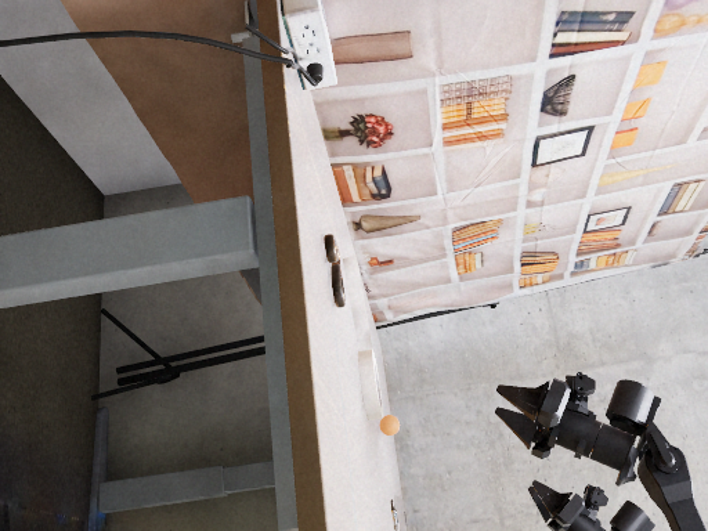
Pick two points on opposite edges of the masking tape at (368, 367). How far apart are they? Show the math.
Actual size ≈ 26.7 cm
Edge pixels: (351, 255), (375, 418)
Size in pixels = √((375 - 351)² + (418 - 255)²) = 165 px
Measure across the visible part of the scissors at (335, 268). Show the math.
Actual size ≈ 9.3 cm
Edge pixels: (329, 233), (342, 306)
Size in pixels = √((342 - 329)² + (306 - 233)²) = 74 px
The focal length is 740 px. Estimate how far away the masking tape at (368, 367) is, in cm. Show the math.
Depth = focal length · actual size / size in pixels = 740 · 26.7 / 165 = 119.7 cm
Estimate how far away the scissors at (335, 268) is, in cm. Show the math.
Depth = focal length · actual size / size in pixels = 740 · 9.3 / 74 = 93.0 cm
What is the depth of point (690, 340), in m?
2.128
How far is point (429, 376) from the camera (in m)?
2.169
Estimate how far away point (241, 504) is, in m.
2.079
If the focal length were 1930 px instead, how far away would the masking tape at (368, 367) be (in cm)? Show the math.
Depth = focal length · actual size / size in pixels = 1930 · 26.7 / 165 = 312.3 cm
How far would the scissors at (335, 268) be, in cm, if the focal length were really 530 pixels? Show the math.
Depth = focal length · actual size / size in pixels = 530 · 9.3 / 74 = 66.6 cm
